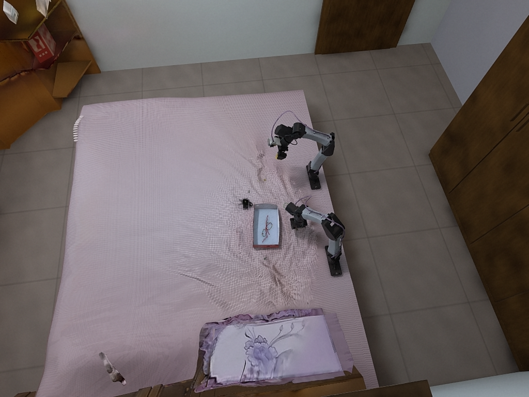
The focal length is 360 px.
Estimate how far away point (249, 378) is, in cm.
175.5
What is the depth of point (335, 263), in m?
2.253
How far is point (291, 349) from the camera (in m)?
1.876
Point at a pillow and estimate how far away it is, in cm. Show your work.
Location: (320, 347)
Endpoints: (198, 355), (346, 341)
Size in the image = √((346 − 198)² + (355 − 341)²) = 149 px
True size ≈ 79.0 cm
Distance from the camera = focal length × true size / size in the image = 360 × 79.0 / 149 = 190.9 cm
